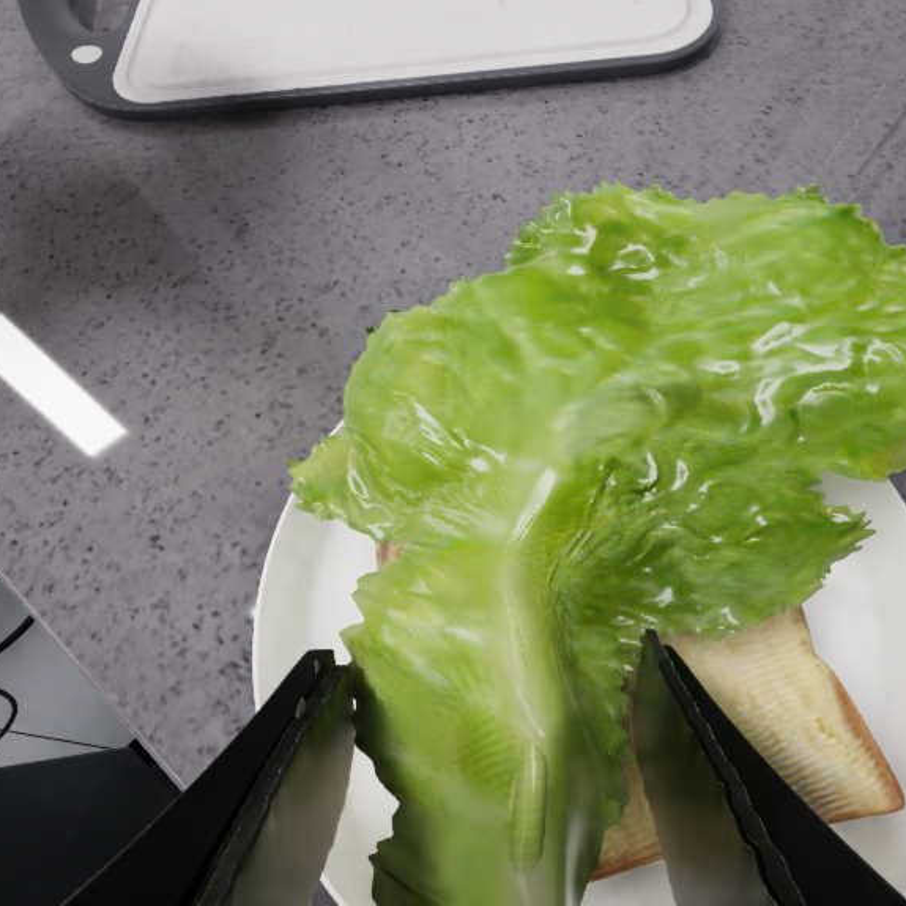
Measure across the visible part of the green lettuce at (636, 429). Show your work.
Real size ~ 14.2 cm
Edge pixels: (357, 747), (835, 203)
Size in pixels = sqrt((835 - 357)**2 + (747 - 203)**2) = 724 px
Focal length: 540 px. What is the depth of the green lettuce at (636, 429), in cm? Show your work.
Depth = focal length * real size / size in pixels = 540 * 14.2 / 724 = 10.6 cm
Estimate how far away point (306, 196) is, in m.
0.239
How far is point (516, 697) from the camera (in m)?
0.087
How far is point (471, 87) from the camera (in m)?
0.255
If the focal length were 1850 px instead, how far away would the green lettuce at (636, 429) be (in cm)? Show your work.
Depth = focal length * real size / size in pixels = 1850 * 14.2 / 724 = 36.3 cm
